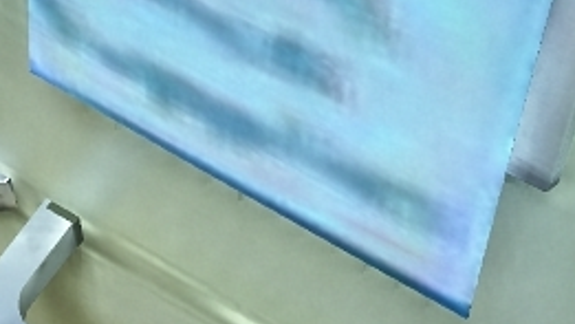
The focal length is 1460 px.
what depth is the paper note seen at (373, 58) at
Measure in millimetres. Answer: 178 mm
what depth is point (397, 309) at
Measure in millimetres. Answer: 234 mm
what depth is point (146, 111) at
Measure in millimetres. Answer: 215 mm
